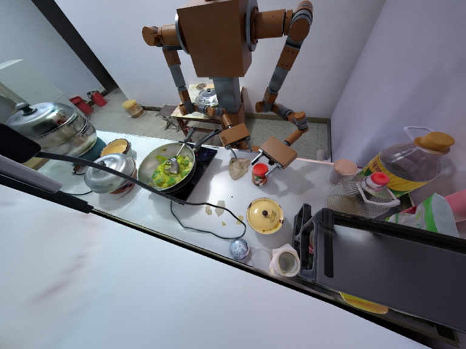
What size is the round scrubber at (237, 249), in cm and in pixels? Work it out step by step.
Real span ≈ 8.2 cm
Opposite edges: (229, 249), (249, 249)
Span in the image = 249 − 229 = 20 px
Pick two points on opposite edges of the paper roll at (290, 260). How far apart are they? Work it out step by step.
Real span ≈ 8.3 cm
Opposite edges: (273, 257), (300, 262)
Span in the image = √((300 − 273)² + (262 − 257)²) = 27 px
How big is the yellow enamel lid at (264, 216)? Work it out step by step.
Real span ≈ 15.6 cm
Opposite edges: (245, 216), (283, 216)
Span in the image = 283 − 245 = 38 px
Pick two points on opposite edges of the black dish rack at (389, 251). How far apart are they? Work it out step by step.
Real span ≈ 15.7 cm
Opposite edges: (373, 302), (392, 222)
Span in the image = √((392 − 373)² + (302 − 222)²) = 82 px
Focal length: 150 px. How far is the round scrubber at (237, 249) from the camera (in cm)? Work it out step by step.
Depth = focal length × real span ÷ span in the image = 150 × 8.2 ÷ 20 = 61.5 cm
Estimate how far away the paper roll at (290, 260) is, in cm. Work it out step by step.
Depth = focal length × real span ÷ span in the image = 150 × 8.3 ÷ 27 = 46.1 cm
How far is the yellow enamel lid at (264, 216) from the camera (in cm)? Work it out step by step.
Depth = focal length × real span ÷ span in the image = 150 × 15.6 ÷ 38 = 61.6 cm
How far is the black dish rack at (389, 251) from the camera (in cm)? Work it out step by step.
Depth = focal length × real span ÷ span in the image = 150 × 15.7 ÷ 82 = 28.7 cm
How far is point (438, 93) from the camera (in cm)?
57.3
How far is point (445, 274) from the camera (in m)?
0.245
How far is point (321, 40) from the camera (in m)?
1.382
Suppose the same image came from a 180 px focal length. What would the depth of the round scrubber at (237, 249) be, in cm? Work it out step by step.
Depth = focal length × real span ÷ span in the image = 180 × 8.2 ÷ 20 = 73.8 cm
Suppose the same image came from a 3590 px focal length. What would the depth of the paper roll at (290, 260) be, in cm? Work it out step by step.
Depth = focal length × real span ÷ span in the image = 3590 × 8.3 ÷ 27 = 1103.6 cm
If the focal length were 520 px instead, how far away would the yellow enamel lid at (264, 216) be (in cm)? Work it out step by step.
Depth = focal length × real span ÷ span in the image = 520 × 15.6 ÷ 38 = 213.5 cm
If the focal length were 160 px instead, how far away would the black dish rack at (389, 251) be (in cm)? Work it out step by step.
Depth = focal length × real span ÷ span in the image = 160 × 15.7 ÷ 82 = 30.6 cm
